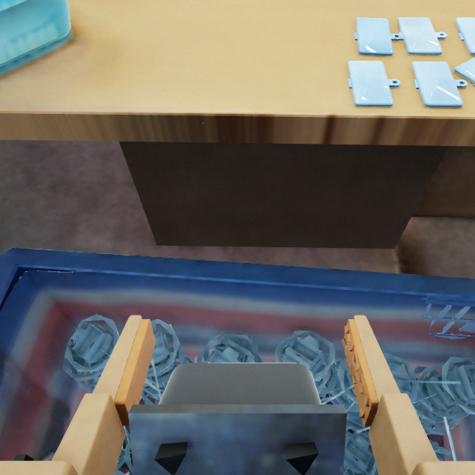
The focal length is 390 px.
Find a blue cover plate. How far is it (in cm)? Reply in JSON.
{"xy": [439, 76], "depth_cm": 26.5}
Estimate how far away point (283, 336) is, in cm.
75.4
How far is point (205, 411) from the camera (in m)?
0.048
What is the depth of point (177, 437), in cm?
4.9
